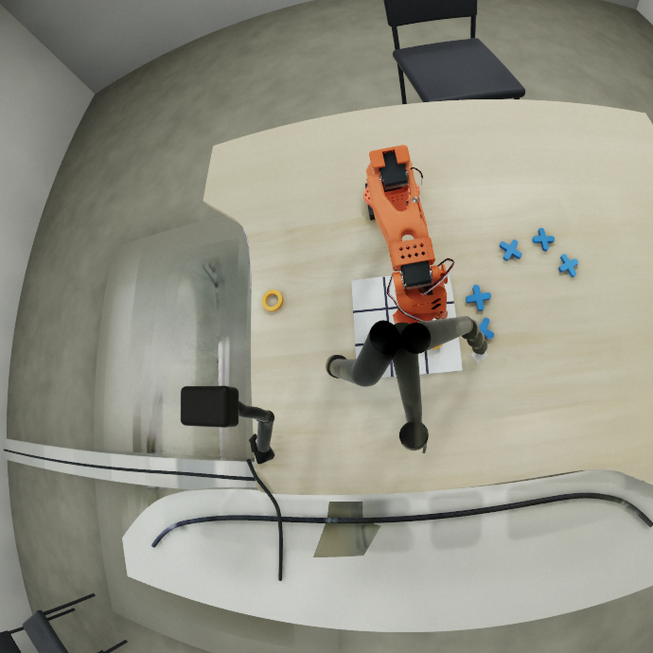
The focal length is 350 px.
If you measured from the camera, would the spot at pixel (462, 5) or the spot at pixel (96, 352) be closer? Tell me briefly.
It looks like the spot at pixel (462, 5) is nearer.

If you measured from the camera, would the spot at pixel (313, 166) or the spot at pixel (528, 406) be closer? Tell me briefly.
It looks like the spot at pixel (528, 406) is nearer.

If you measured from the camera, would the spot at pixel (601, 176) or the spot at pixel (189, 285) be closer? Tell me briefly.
It looks like the spot at pixel (601, 176) is nearer.

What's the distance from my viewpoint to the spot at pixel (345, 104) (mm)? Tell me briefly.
Maybe 1703 millimetres.

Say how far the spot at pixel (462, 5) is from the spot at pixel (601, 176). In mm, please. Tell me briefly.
~1022 millimetres

